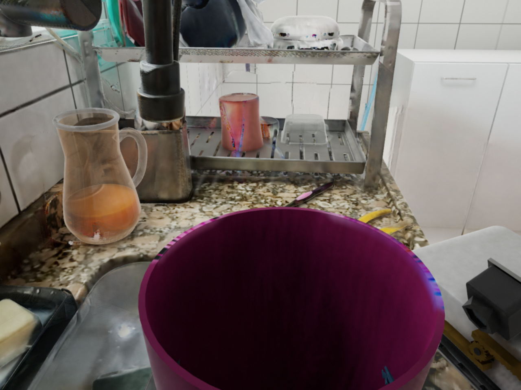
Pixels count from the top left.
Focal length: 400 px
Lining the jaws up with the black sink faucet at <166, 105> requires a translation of 0.104 meters to the left and 0.103 meters up.
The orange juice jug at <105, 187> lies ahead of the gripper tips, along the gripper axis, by 0.370 meters.
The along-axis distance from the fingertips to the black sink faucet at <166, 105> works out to 0.273 meters.
